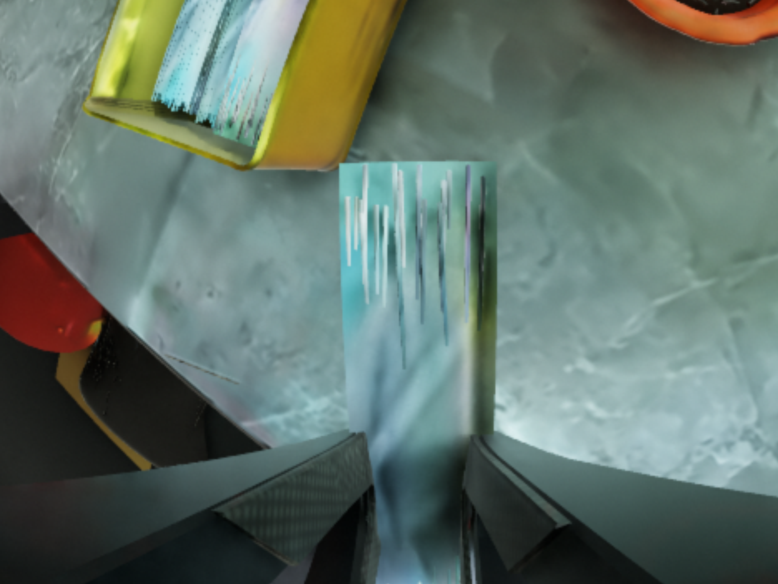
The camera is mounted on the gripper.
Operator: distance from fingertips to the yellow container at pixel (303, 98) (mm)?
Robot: From the fingertips, the distance to the yellow container at pixel (303, 98) comes to 99 millimeters.
